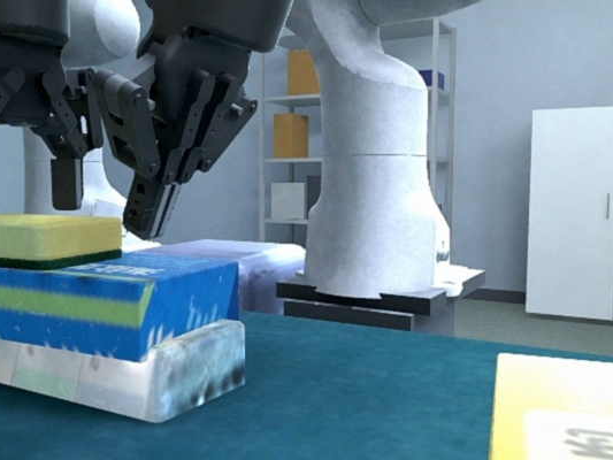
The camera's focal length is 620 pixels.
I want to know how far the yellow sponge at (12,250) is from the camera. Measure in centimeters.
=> The depth of the yellow sponge at (12,250) is 35.4 cm.
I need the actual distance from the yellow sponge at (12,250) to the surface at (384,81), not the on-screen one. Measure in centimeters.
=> A string stretched from the yellow sponge at (12,250) to the surface at (384,81) would measure 38.5 cm.
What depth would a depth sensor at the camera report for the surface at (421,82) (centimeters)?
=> Relative to the camera, the surface at (421,82) sits at a depth of 62.9 cm.
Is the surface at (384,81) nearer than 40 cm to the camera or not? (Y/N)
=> N
